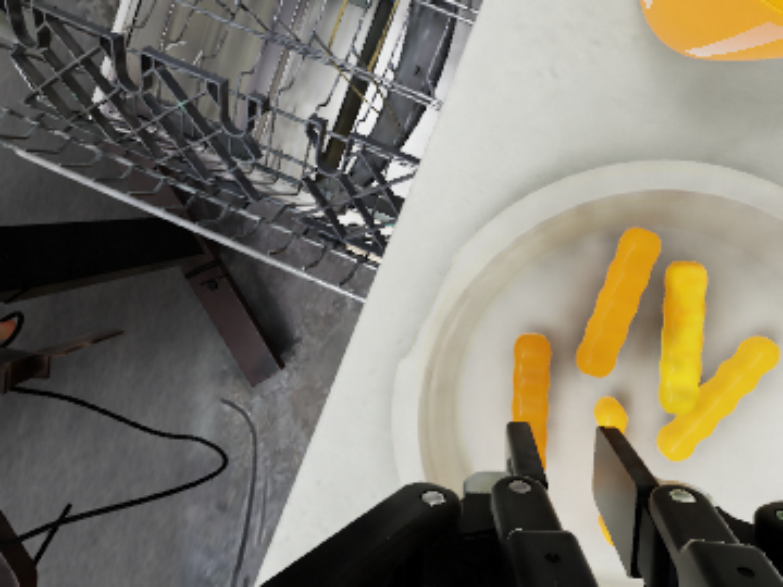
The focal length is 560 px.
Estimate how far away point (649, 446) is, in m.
0.206
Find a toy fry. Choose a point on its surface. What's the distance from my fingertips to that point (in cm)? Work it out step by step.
Where the fingertips would meet: at (560, 457), depth ≈ 16.2 cm
Toy fry: at (684, 331), depth ≈ 19.2 cm
Ahead = object depth − fingertip depth = 19.2 − 16.2 = 3.0 cm
Right of the fingertips ≈ 4.9 cm
Down from the fingertips ≈ -3.3 cm
Distance = √(ahead² + right² + down²) = √(3.0² + 4.9² + (-3.3)²) = 6.6 cm
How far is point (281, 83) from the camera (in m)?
0.846
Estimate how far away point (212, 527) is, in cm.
119.0
